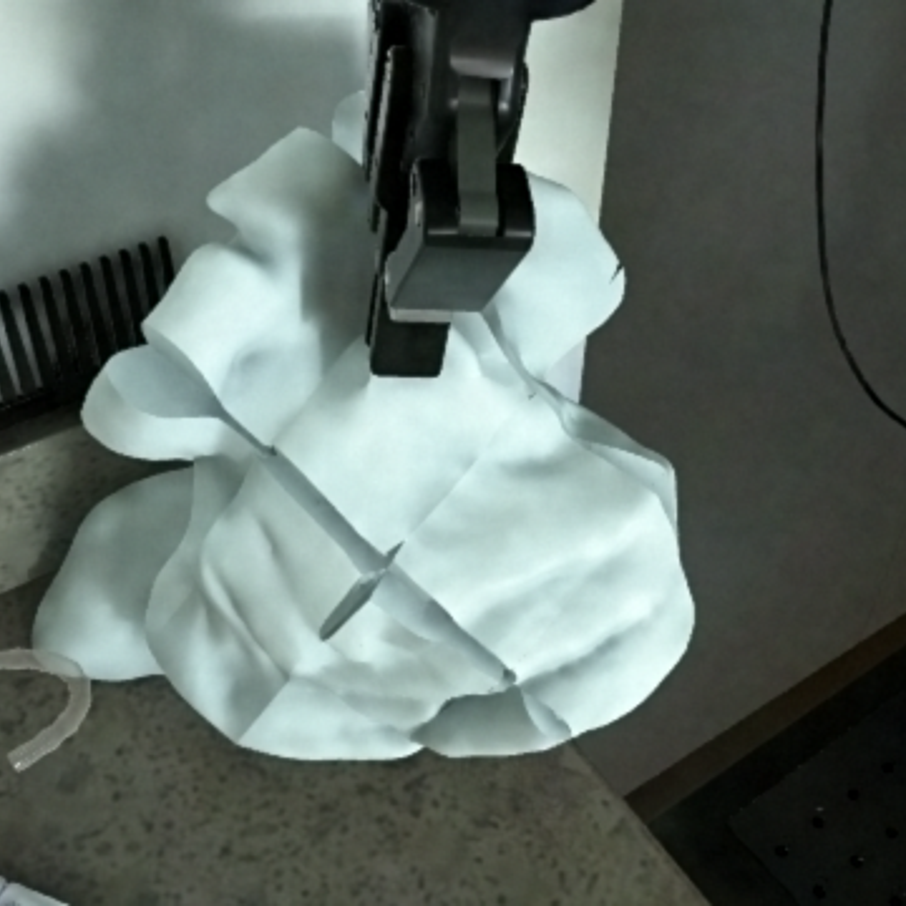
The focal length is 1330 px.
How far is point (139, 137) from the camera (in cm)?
50.1
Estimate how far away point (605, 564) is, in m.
0.44
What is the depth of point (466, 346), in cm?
41.2
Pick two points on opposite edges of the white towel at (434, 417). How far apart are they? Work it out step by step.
True size ≈ 23.2 cm
Edge pixels: (277, 754), (547, 179)
Size in the image = √((547 - 277)² + (754 - 179)²) = 635 px
